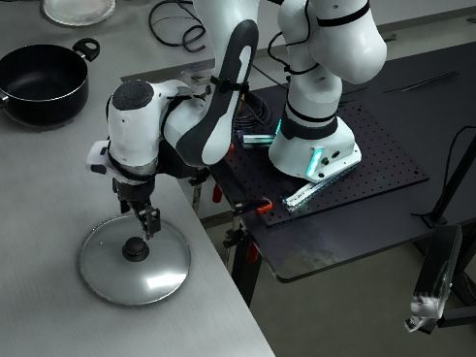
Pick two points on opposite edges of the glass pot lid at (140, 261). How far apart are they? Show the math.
Actual size ≈ 24.5 cm
Edges: (79, 250), (189, 270)
Size in pixels = √((189 - 79)² + (270 - 250)²) = 112 px
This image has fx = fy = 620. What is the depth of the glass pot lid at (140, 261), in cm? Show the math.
Depth = focal length × actual size / size in pixels = 620 × 24.5 / 112 = 135.6 cm
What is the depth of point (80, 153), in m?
1.578
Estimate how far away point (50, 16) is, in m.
1.943
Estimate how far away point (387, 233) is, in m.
1.412
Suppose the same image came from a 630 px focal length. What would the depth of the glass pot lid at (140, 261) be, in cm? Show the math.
Depth = focal length × actual size / size in pixels = 630 × 24.5 / 112 = 137.8 cm
